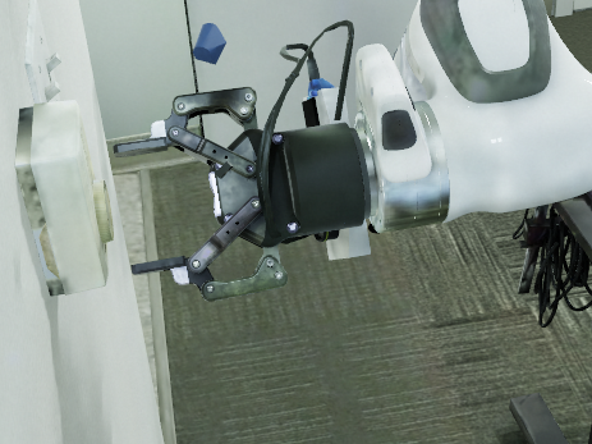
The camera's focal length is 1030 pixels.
What's the depth of the light switch plate at (36,83) in this frame?
Maybe 76.3 cm.

Find the real distance, not the image one, between the thermostat dial at (99,197) and the point at (293,39).
It comes to 200.2 cm.

Give me the range from the camera to the point at (30,83).
About 75.8 cm from the camera.

